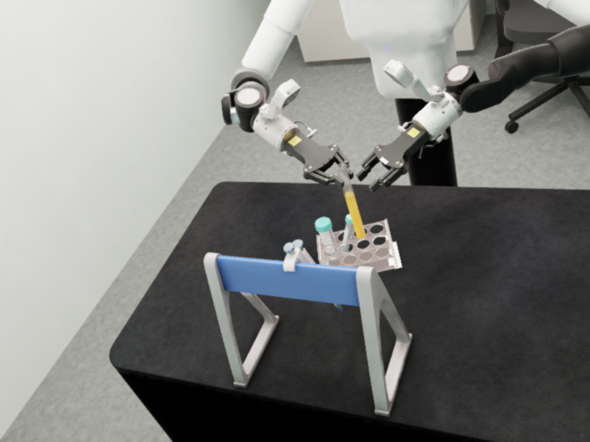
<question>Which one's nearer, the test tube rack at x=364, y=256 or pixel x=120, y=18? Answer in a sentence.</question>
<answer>Looking at the test tube rack at x=364, y=256 and pixel x=120, y=18, what sits nearer the lens is the test tube rack at x=364, y=256.</answer>
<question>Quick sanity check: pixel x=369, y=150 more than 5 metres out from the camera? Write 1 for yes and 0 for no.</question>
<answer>0</answer>
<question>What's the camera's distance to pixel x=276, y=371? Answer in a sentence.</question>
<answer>Pixel x=276, y=371 is at a depth of 1.19 metres.</answer>
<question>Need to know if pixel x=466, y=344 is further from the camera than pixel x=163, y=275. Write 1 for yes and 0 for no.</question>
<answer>0</answer>
